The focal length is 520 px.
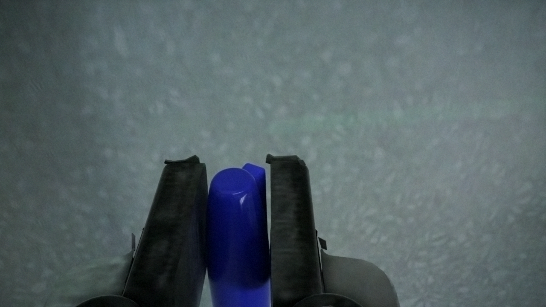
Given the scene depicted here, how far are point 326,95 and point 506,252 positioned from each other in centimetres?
11.8

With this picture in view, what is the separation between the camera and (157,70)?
189 mm

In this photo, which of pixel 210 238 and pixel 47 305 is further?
pixel 210 238

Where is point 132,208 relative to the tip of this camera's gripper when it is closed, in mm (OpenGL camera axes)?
(-50, -12, -103)

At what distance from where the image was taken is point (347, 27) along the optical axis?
7.37 inches

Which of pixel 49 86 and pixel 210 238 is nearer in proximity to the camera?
pixel 210 238

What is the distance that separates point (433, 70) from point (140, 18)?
0.357 feet

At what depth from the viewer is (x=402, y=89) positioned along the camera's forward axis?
0.199 m

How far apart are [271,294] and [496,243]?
0.555ft

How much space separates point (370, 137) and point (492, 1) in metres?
0.066

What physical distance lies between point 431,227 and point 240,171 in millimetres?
158

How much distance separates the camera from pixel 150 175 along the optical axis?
20.8 centimetres

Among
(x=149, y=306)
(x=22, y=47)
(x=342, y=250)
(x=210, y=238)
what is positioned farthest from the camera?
(x=342, y=250)

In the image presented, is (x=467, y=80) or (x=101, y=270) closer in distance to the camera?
(x=101, y=270)

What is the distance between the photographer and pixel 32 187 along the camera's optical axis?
20.7cm

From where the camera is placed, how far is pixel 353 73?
0.195 metres

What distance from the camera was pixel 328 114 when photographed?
0.202 m

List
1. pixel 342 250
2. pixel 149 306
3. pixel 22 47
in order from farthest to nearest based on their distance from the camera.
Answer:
pixel 342 250, pixel 22 47, pixel 149 306

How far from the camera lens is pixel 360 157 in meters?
0.212

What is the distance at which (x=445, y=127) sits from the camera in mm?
208

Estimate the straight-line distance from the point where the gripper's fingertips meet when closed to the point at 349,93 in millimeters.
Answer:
100

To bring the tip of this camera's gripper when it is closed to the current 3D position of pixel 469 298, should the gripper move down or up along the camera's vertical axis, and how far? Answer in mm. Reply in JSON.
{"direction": "down", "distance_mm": 59}

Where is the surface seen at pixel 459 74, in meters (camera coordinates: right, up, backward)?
(0.071, 0.030, -0.198)

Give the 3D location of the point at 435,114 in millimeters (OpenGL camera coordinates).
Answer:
(64, 15, -205)

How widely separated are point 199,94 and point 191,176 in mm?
98

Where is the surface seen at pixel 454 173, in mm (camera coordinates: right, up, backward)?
(76, -8, -218)

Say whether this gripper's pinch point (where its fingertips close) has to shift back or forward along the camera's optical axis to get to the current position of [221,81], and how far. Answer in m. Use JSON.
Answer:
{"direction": "forward", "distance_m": 0.081}
